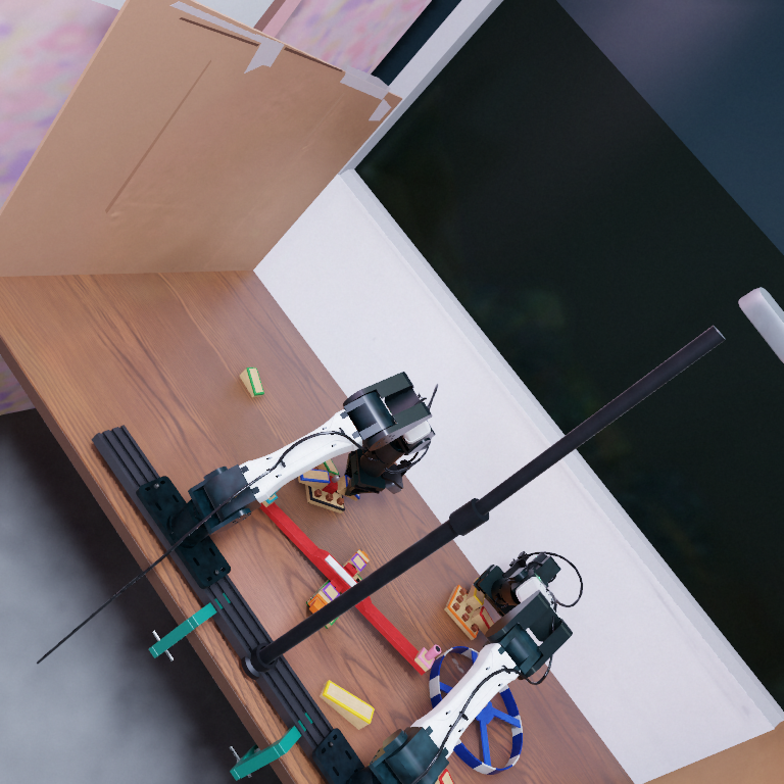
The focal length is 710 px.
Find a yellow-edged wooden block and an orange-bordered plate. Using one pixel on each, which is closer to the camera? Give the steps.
Yellow-edged wooden block: at (338, 701), depth ≈ 122.2 cm
Orange-bordered plate: at (459, 606), depth ≈ 163.0 cm
Depths: 122.2 < 163.0
Answer: yellow-edged wooden block
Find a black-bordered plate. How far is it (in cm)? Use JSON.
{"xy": [315, 493], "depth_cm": 152.7}
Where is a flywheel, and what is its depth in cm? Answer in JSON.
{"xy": [515, 719], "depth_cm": 152.1}
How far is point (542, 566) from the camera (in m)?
1.519
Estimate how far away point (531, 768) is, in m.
1.501
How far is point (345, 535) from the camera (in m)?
1.545
